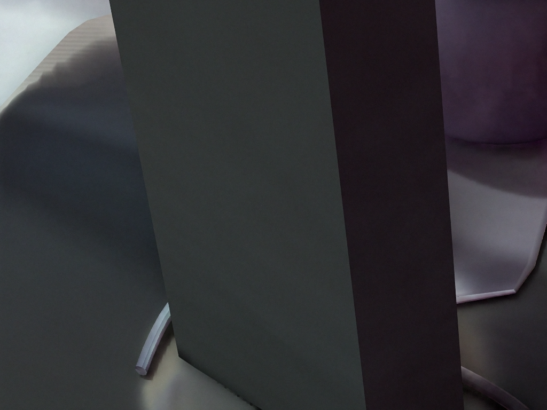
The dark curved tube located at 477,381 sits 0.557m from the camera.
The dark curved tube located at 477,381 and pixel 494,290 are 0.034m apart.
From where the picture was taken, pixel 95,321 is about 0.582m away.
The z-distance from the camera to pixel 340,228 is 0.483m.
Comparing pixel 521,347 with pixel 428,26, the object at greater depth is pixel 521,347.
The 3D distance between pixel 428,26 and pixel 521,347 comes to 0.139m.
